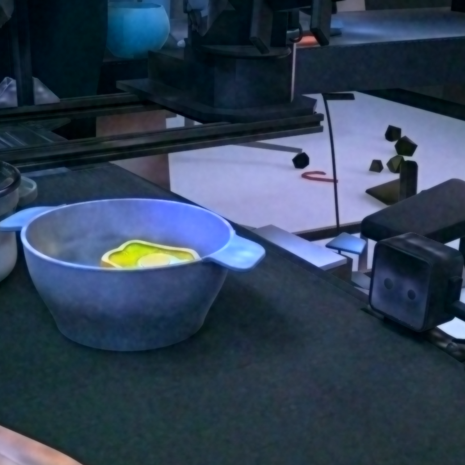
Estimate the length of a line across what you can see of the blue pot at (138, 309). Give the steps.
True size ≈ 12.2 cm
Edges: (33, 283), (259, 262)
Size in the image = √((259 - 33)² + (283 - 262)²) = 227 px
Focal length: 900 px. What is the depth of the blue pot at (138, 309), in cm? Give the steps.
Depth = focal length × true size / size in the image = 900 × 12.2 / 227 = 48.4 cm
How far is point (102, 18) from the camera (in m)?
1.067
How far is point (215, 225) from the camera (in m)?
0.546
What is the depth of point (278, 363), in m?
0.492
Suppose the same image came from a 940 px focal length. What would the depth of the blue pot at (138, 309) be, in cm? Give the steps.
Depth = focal length × true size / size in the image = 940 × 12.2 / 227 = 50.5 cm
